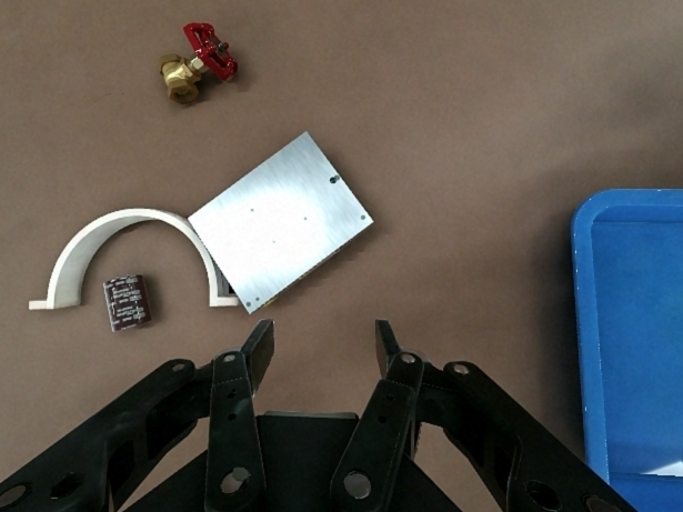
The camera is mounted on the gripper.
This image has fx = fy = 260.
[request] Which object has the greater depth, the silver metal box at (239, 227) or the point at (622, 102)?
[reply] It would be the point at (622, 102).
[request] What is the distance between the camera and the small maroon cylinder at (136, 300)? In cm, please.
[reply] I'd estimate 23.2 cm.
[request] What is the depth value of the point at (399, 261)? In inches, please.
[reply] It's about 10.1 in away.
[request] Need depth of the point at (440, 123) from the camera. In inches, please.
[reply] It's 10.2 in away.
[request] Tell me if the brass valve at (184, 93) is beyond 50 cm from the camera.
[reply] Nope.
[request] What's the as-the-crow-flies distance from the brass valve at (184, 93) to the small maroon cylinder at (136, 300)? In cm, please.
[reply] My estimate is 21.3 cm.
